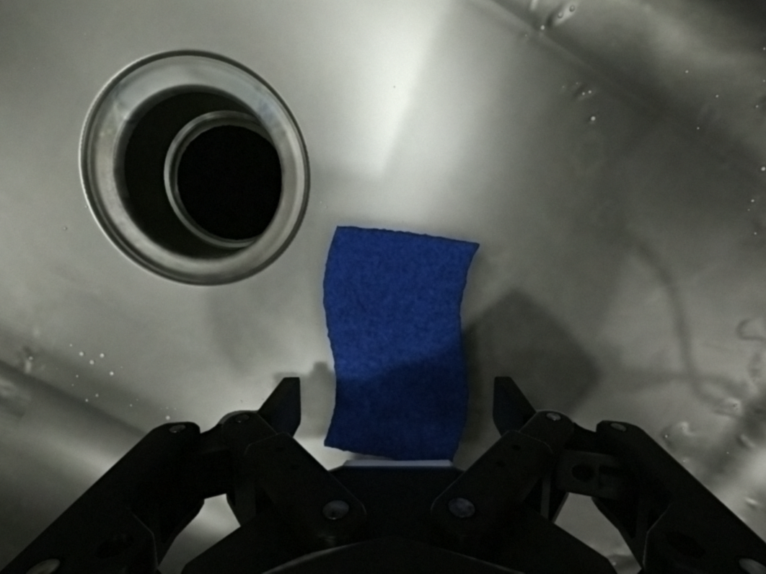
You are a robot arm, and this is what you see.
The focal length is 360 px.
Input: How far forward, along the gripper's axis, is the spot at (319, 212) from the tips of the jaws? No need to be exact.
Output: 3 centimeters.
Input: how much do we translate the arm in the plane normal to the approach direction to target the spot at (319, 212)
No need to be exact.
Output: 4 centimeters to the left, then 8 centimeters up.
Input: Camera-to-spot at (61, 364) range? No need to be exact.
Output: 20 centimeters.
Input: How far from the camera would you say the spot at (83, 47) is? No need to be exact.
Output: 18 centimeters.
Input: Give the horizontal offset in the image from the fingertips to the spot at (61, 364). No need to be exact.
Output: 18 centimeters to the left.
Input: Please state the horizontal and vertical adjustment that aligns the gripper's axis with the spot at (83, 47). No need to be exact.
Output: 16 centimeters to the left, then 16 centimeters up.
